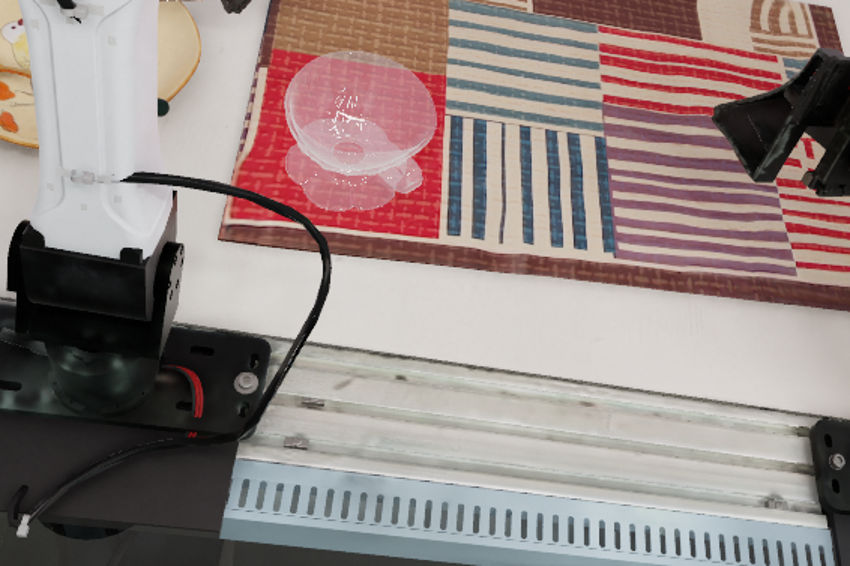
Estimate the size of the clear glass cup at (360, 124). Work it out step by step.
Actual size: about 12.7 cm
Opposite edges: (359, 51), (362, 210)
Apparent size = sqrt((362 - 359)^2 + (210 - 51)^2) = 159 px
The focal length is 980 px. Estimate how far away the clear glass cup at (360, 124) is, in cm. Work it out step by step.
Depth = focal length * actual size / apparent size = 980 * 12.7 / 159 = 78.3 cm
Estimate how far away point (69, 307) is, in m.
0.561
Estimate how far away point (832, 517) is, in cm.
72.6
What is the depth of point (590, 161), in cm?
88.0
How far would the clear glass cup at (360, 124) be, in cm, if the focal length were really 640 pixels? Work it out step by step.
Depth = focal length * actual size / apparent size = 640 * 12.7 / 159 = 51.1 cm
